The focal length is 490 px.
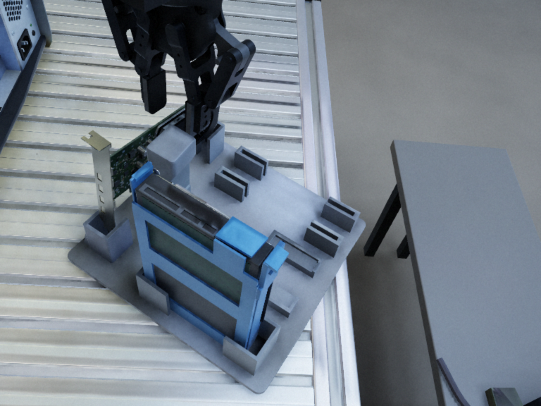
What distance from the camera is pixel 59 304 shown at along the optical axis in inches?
17.14

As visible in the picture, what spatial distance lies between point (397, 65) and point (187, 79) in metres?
1.54

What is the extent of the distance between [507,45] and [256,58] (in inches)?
64.17

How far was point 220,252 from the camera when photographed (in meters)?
0.31

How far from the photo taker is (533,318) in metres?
0.82

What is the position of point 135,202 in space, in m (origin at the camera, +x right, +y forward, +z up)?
(-0.090, 0.331, 0.000)

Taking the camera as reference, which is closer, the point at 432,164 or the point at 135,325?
the point at 135,325

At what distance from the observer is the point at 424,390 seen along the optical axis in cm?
109.3

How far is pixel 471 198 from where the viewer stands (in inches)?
37.88

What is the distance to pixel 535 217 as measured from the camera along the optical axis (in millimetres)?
1426

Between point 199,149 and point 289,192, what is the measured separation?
0.363 feet

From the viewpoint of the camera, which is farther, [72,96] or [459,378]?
[459,378]

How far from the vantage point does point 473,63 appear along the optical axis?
183.6 centimetres

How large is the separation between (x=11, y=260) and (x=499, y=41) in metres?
1.99

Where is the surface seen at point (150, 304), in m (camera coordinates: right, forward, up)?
(-0.107, 0.439, -0.090)

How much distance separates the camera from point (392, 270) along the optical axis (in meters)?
1.27

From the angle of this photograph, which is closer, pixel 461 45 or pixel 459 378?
pixel 459 378
